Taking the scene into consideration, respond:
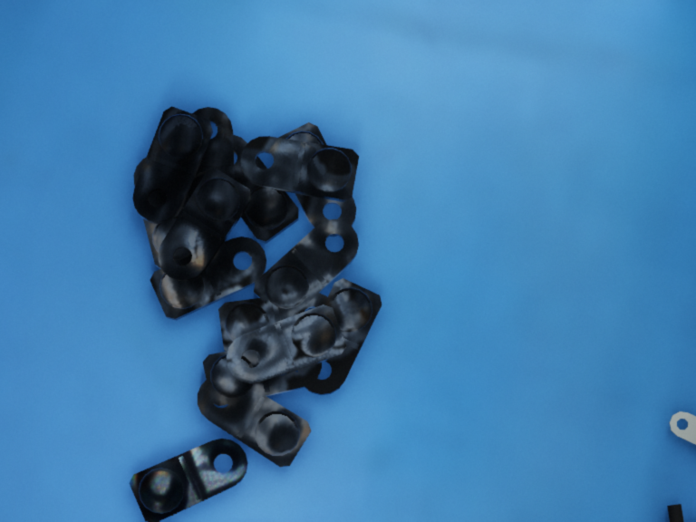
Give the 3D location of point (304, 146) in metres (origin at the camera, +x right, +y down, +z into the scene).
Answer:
(-0.016, -0.043, 0.649)

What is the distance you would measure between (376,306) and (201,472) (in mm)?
90

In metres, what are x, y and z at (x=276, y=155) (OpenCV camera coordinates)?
(-0.027, -0.040, 0.650)

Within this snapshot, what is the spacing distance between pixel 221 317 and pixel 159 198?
51 millimetres

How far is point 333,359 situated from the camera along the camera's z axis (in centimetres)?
64.7

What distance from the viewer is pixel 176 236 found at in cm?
64.5

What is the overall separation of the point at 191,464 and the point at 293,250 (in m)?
0.09

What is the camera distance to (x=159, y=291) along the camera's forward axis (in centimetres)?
64.9

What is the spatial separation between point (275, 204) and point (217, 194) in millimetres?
23

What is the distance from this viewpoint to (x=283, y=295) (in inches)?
25.36

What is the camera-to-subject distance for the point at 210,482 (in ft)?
2.10

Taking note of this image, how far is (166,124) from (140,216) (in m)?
0.04

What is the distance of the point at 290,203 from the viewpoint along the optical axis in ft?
2.16

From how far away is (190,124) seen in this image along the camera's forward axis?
64.6 cm

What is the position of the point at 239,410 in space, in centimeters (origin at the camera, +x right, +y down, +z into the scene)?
(-4.0, 5.5, 64.4)

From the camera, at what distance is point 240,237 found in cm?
65.3

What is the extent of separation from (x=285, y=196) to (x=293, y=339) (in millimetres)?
56

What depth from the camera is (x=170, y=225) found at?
647mm
